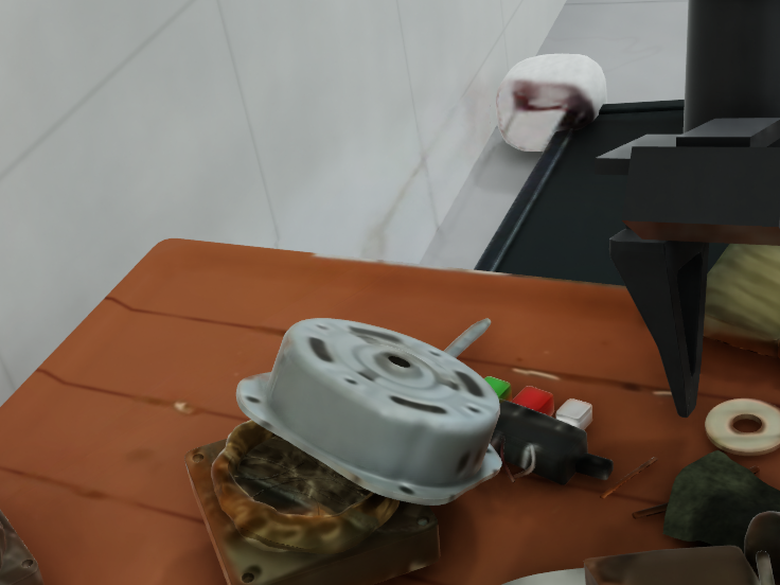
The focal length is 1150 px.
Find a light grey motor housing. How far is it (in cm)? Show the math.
Position in the image: (372, 393)
Edges: (280, 344), (495, 475)
Span in pixels = √((495 - 280)² + (475 - 344)²) = 252 px
Physical span ≈ 9.1 cm
Depth = focal length · physical span / span in pixels = 1150 · 9.1 / 252 = 41.5 cm
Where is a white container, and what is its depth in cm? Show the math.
Position in the image: (567, 95)
Edges: (498, 126), (599, 66)
Span in pixels = √((599 - 498)² + (126 - 66)²) = 117 px
Physical span ≈ 13.2 cm
Depth = focal length · physical span / span in pixels = 1150 · 13.2 / 117 = 129.7 cm
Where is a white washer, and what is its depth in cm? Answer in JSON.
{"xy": [759, 408], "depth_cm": 44.4}
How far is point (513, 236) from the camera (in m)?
1.167
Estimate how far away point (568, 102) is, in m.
1.289
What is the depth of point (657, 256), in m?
0.398
